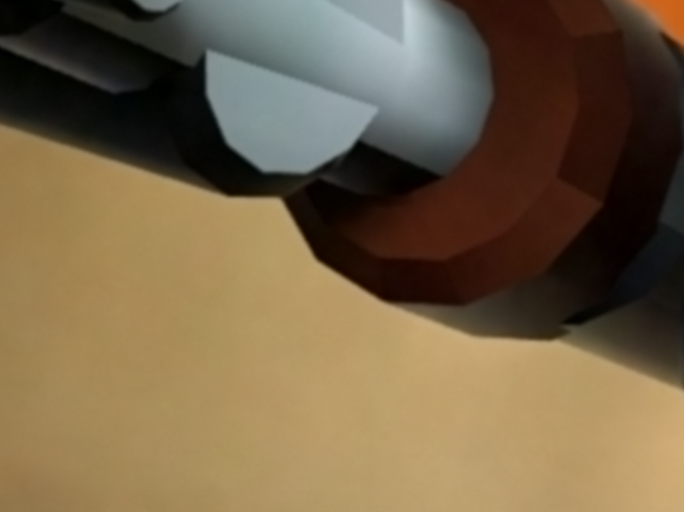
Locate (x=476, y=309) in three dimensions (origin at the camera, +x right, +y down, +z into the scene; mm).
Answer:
(10, 4, 234)

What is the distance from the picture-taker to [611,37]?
0.757 feet

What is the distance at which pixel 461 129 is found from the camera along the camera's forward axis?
0.230 metres

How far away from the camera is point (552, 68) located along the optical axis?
23.0cm

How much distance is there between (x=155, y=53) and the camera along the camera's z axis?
0.681 feet

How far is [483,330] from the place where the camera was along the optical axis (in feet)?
0.806

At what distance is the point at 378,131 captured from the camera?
22.5cm

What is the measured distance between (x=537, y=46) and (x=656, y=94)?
0.011 meters

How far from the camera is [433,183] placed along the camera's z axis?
232 mm

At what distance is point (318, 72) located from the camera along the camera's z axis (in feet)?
0.713

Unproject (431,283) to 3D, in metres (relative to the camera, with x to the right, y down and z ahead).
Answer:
(0.007, 0.002, 0.233)

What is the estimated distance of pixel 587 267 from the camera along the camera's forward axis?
0.235 m

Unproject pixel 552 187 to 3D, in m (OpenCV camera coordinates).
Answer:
(0.015, -0.005, 0.228)
